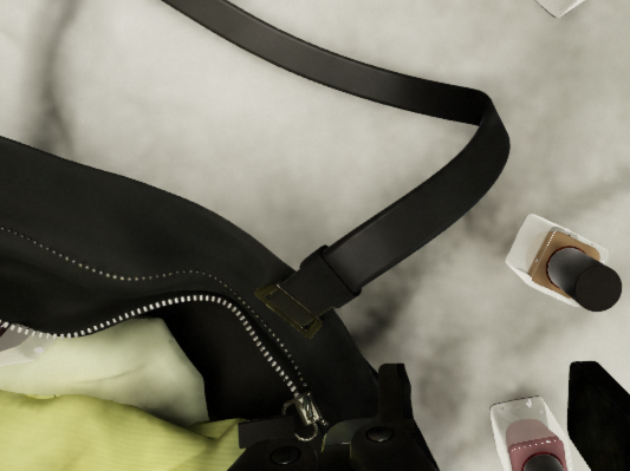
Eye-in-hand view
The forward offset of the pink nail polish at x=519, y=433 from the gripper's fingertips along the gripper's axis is 9.4 cm.
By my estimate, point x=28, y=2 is 27.4 cm from the camera.
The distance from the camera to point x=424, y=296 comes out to 29.6 cm.
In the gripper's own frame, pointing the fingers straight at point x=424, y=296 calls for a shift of 0.3 cm left and 1.0 cm down.
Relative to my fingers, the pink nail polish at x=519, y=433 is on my right.
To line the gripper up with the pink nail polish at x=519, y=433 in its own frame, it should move 3.6 cm right and 6.3 cm down.
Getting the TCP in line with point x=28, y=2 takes 18.1 cm left and 12.5 cm up.
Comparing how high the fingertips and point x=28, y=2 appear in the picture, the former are lower.
